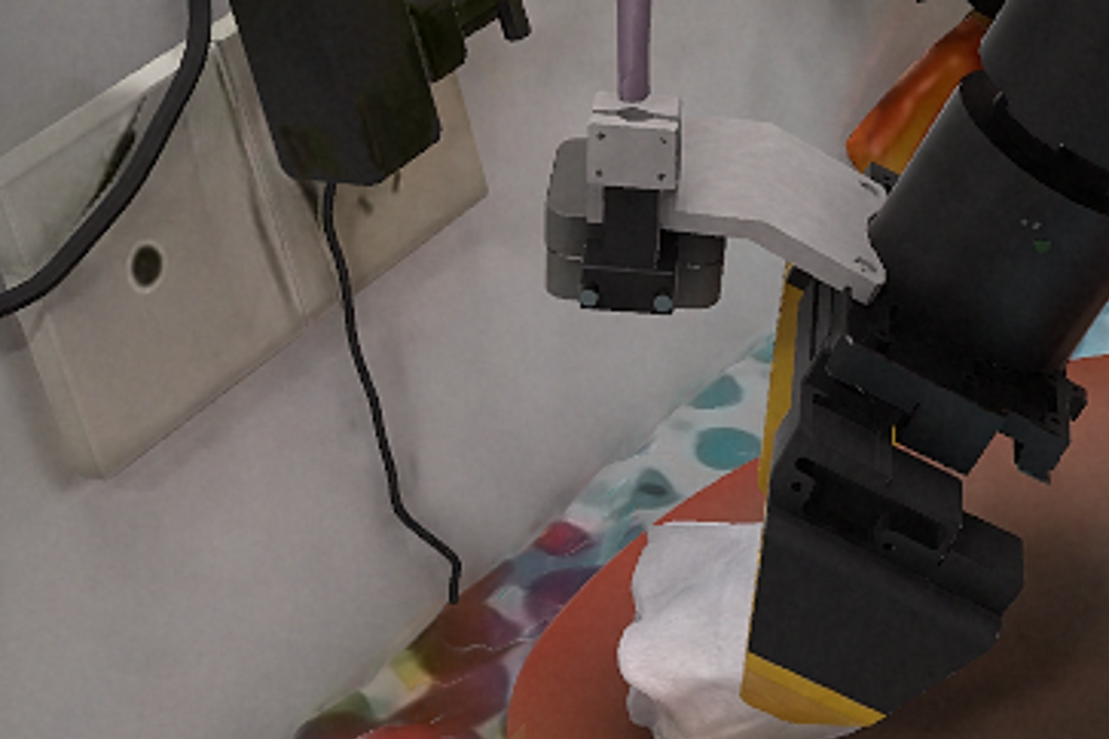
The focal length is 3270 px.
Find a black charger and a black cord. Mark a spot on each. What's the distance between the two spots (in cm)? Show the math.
Black charger: pixel (380, 108), depth ≈ 85.9 cm
Black cord: pixel (139, 169), depth ≈ 82.4 cm
Difference across the image ≈ 5.8 cm
Depth difference = 85.9 - 82.4 = 3.5 cm
Total distance = √(difference across the image² + depth difference²) = √(5.8² + 3.5²) = 6.8 cm
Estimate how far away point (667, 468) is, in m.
1.019
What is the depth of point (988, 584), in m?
0.738
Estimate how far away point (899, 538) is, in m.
0.731
